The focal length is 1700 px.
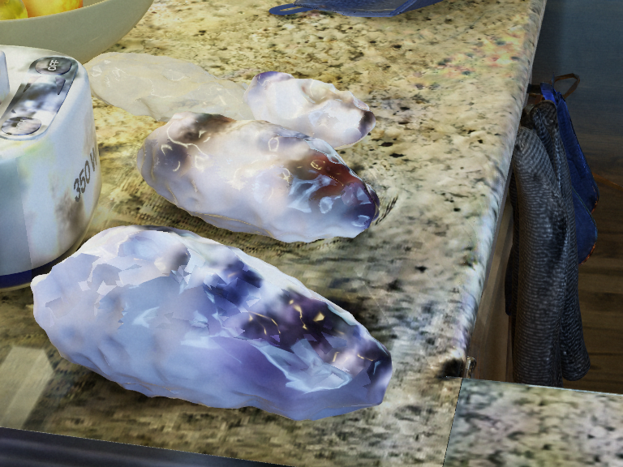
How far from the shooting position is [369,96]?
1.554 m

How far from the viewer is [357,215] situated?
1301mm

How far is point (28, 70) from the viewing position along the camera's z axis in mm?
1317

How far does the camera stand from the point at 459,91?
1.560 m

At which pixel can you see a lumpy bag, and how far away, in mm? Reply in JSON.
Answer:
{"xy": [234, 317], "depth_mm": 1112}

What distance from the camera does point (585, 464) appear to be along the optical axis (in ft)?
3.594

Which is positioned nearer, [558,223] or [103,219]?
[103,219]

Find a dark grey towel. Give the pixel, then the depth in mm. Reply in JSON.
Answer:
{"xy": [564, 353], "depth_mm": 1860}

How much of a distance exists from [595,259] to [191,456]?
2022 millimetres

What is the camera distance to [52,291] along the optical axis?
114.9cm

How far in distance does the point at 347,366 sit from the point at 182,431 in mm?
120

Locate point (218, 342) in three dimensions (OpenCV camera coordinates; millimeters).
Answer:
(-60, 71, 1109)

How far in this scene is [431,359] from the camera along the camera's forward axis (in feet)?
3.933

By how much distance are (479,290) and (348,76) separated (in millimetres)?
366

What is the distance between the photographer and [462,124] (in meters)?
1.503

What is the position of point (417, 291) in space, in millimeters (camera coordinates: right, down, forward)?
(79, 43, 1274)

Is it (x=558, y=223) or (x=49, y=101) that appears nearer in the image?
(x=49, y=101)

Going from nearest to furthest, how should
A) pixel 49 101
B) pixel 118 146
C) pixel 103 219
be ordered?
1. pixel 49 101
2. pixel 103 219
3. pixel 118 146

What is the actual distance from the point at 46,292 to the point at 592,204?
972mm
